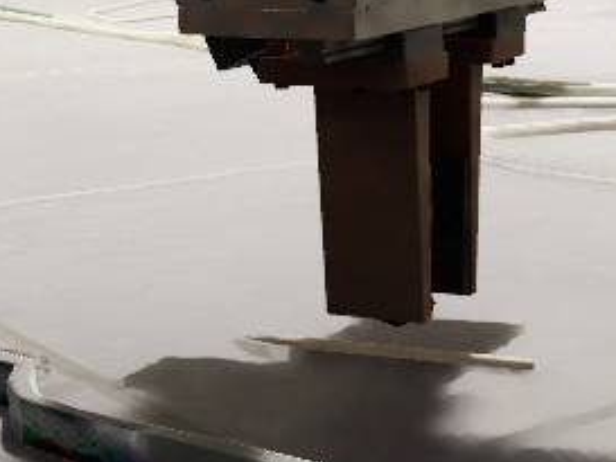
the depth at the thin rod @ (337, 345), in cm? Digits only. 46.3
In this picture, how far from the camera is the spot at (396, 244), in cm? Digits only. 43.1
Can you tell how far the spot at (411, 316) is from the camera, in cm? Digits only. 43.4
